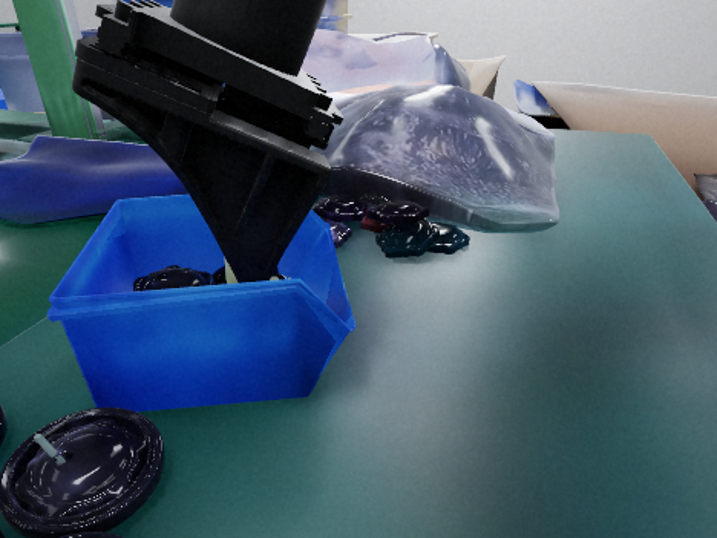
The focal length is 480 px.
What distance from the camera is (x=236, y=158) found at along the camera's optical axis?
0.672 feet

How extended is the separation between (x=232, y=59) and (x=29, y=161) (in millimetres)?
545

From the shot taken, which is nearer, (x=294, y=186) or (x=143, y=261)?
(x=294, y=186)

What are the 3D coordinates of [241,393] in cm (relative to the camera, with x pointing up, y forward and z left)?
(-6.0, 22.3, 5.7)

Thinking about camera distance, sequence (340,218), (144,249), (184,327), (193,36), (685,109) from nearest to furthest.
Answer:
1. (193,36)
2. (184,327)
3. (144,249)
4. (340,218)
5. (685,109)

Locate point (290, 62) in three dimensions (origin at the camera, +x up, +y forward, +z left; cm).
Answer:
(8.3, 19.7, 2.9)

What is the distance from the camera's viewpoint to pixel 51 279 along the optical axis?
0.37m

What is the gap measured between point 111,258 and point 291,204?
4.47 inches

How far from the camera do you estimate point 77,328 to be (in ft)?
0.62

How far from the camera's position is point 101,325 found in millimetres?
192

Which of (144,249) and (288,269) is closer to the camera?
(144,249)

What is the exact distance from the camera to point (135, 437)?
0.634 feet

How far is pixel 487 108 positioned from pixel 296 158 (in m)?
0.34

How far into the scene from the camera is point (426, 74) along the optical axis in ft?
2.29

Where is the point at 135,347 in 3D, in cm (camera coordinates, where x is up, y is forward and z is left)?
(-3.4, 20.0, 9.8)

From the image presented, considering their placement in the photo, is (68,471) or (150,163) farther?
(150,163)

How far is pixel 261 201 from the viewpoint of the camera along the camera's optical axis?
21.7cm

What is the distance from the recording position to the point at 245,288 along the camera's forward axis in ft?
0.65

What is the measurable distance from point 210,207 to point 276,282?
0.162 ft

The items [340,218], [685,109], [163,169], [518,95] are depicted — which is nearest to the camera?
[340,218]

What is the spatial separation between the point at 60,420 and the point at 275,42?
18.3 centimetres

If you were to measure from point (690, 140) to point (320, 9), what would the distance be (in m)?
0.96

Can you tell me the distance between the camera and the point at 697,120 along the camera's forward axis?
3.468 ft
